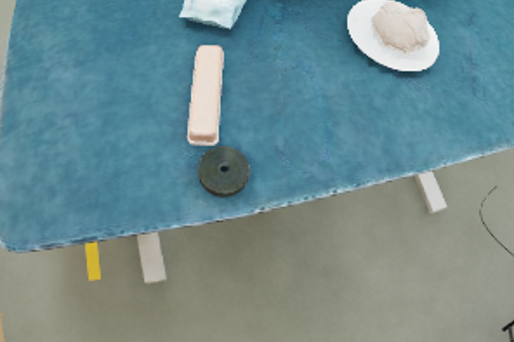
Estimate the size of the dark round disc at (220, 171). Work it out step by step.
Real span ≈ 7.9 cm
Opposite edges: (197, 171), (249, 171)
Span in the image = 249 - 197 = 52 px
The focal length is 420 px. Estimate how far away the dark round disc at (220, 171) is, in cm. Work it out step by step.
Distance = focal length × real span / span in the image = 420 × 7.9 / 52 = 63.8 cm
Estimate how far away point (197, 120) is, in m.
0.671
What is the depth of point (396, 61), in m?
0.792
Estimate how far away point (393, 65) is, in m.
0.769
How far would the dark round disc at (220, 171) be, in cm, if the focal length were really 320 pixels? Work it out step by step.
Distance = focal length × real span / span in the image = 320 × 7.9 / 52 = 48.6 cm
